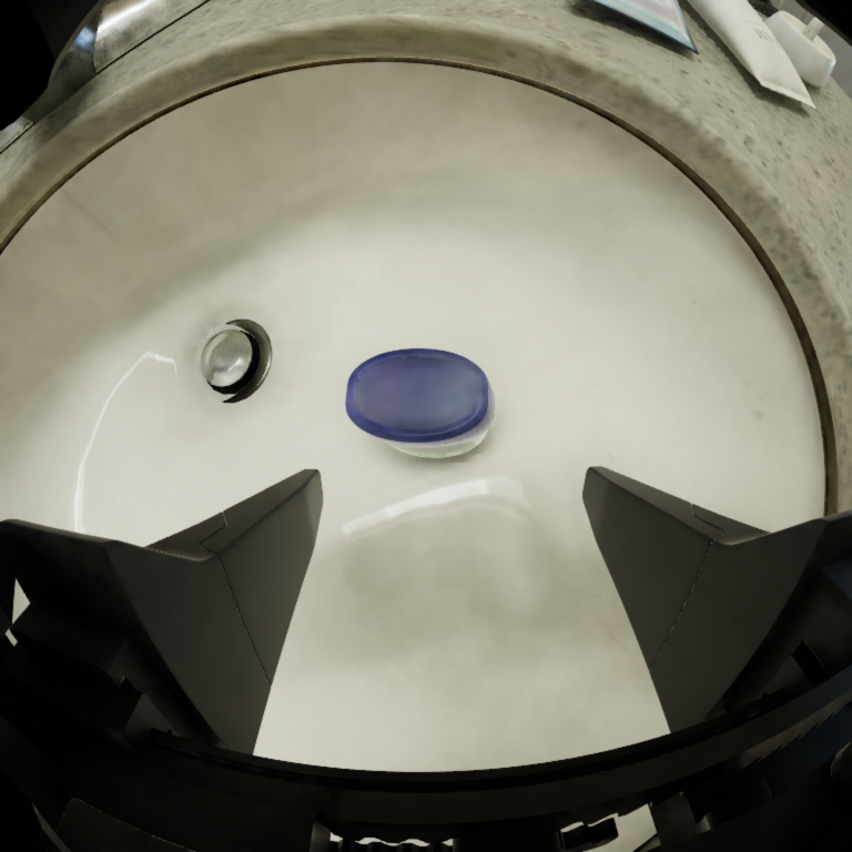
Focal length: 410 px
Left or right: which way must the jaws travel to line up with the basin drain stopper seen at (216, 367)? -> left
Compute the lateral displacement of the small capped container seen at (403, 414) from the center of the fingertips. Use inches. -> left 0.6 inches
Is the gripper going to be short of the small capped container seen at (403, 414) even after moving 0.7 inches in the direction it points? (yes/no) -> yes
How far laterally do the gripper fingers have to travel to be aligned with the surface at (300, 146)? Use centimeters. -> left 6.9 centimeters
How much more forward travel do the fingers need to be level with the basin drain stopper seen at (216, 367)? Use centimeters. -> 11.6 centimeters
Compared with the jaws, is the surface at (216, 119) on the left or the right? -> left
